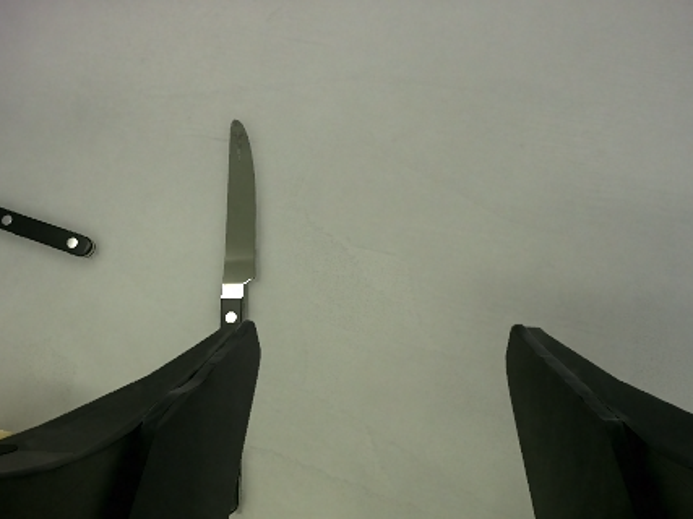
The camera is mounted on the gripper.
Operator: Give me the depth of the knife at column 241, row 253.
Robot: 0.373 m
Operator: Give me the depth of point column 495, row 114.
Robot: 0.376 m
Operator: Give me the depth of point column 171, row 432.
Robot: 0.094 m
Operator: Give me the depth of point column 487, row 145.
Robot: 0.372 m
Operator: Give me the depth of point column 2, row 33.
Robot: 0.441 m
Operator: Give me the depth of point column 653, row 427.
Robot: 0.085 m
